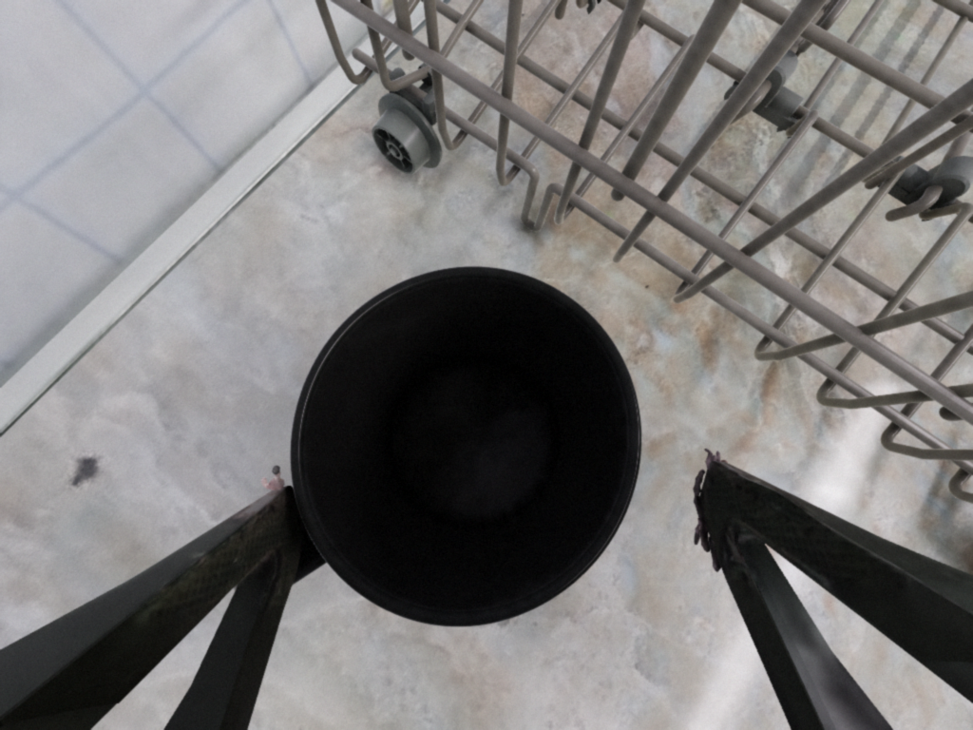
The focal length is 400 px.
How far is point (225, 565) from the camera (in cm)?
6.9
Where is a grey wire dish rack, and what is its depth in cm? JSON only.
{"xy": [801, 27], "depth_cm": 6.9}
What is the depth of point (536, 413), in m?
0.178
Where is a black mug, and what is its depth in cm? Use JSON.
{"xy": [527, 402], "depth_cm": 17.9}
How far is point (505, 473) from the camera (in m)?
0.172
